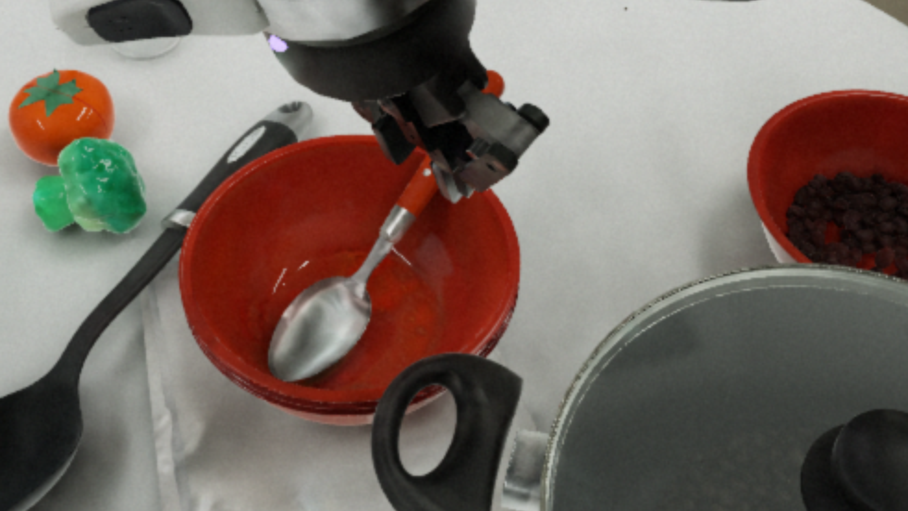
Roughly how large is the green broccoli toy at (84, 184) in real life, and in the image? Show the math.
Physical size ≈ 5.8 cm
Edges: (35, 183), (145, 186)
Size in the image = √((145 − 35)² + (186 − 183)²) = 110 px
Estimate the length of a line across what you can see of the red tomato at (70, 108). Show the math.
Physical size ≈ 5.9 cm
Edges: (13, 139), (108, 89)
Size in the image = √((108 − 13)² + (139 − 89)²) = 107 px
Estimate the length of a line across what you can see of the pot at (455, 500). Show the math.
Physical size ≈ 5.1 cm
Edges: (371, 432), (500, 461)
Size in the image = √((500 − 371)² + (461 − 432)²) = 132 px
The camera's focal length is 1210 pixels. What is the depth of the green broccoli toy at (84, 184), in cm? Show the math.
Depth = focal length × physical size / size in the image = 1210 × 5.8 / 110 = 63.8 cm
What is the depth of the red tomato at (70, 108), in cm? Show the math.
Depth = focal length × physical size / size in the image = 1210 × 5.9 / 107 = 66.7 cm
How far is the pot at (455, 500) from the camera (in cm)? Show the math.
Depth = focal length × physical size / size in the image = 1210 × 5.1 / 132 = 46.8 cm
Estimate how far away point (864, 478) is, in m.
0.417
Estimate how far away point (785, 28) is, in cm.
84.2
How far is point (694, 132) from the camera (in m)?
0.761
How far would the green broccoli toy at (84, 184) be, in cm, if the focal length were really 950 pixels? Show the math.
Depth = focal length × physical size / size in the image = 950 × 5.8 / 110 = 50.1 cm
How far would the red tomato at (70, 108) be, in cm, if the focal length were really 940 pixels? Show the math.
Depth = focal length × physical size / size in the image = 940 × 5.9 / 107 = 51.8 cm
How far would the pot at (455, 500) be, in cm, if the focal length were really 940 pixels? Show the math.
Depth = focal length × physical size / size in the image = 940 × 5.1 / 132 = 36.3 cm
